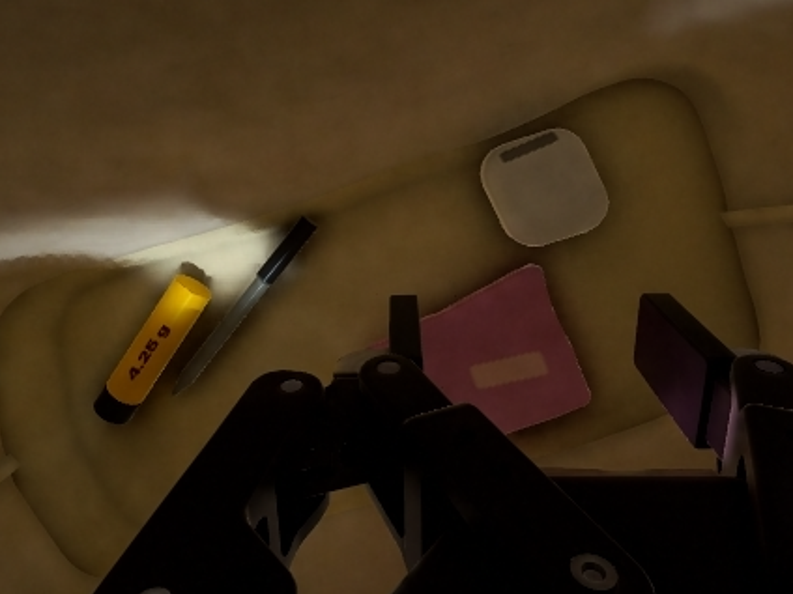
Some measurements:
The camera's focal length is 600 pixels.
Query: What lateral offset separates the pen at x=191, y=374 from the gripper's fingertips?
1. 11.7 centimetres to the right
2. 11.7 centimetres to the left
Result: 2
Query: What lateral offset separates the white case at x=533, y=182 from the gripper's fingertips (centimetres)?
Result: 1.4 centimetres to the right
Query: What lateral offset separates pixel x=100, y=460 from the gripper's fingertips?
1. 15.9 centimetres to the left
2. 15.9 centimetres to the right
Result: 1
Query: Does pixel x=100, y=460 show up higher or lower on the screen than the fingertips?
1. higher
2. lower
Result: 2
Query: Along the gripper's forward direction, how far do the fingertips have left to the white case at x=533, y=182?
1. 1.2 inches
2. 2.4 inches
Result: 2
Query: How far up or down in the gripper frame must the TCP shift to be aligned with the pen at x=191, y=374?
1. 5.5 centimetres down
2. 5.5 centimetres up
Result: 1
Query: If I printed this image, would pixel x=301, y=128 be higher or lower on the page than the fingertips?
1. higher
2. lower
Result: 1
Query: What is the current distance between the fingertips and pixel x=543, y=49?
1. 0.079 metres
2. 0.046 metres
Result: 1
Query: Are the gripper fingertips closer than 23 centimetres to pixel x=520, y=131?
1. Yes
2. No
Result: 1
